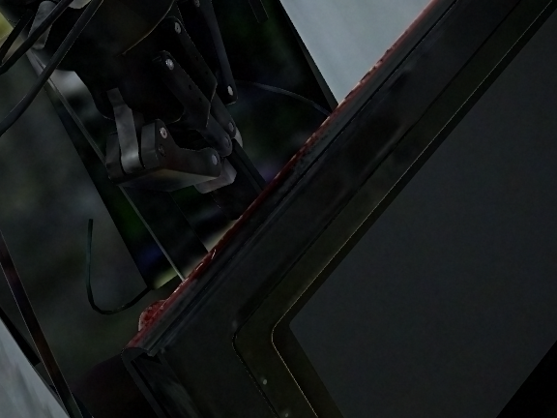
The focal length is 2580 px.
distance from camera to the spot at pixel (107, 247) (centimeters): 320.2
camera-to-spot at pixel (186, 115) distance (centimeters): 118.1
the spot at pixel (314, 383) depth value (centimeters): 119.8
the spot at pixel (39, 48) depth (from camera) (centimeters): 109.8
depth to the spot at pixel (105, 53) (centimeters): 113.0
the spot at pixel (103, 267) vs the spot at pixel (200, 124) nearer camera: spot at pixel (200, 124)
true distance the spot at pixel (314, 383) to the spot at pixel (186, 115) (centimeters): 13.8
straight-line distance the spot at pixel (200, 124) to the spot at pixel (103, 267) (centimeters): 200.4
